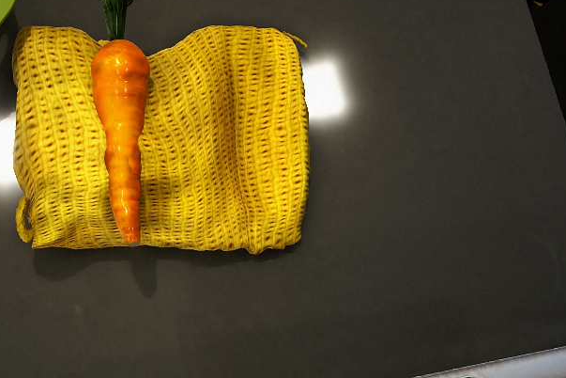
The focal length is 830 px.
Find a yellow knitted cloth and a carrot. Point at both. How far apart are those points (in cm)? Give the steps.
Yellow knitted cloth: at (234, 188), depth ≈ 58.2 cm
Carrot: at (121, 77), depth ≈ 53.2 cm
Gap across the image ≈ 10.0 cm
Depth gap = 58.2 - 53.2 = 5.0 cm
Total distance = √(gap across the image² + depth gap²) = √(10.0² + 5.0²) = 11.2 cm
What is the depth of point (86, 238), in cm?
55.8
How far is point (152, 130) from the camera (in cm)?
55.0
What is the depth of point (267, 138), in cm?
61.0
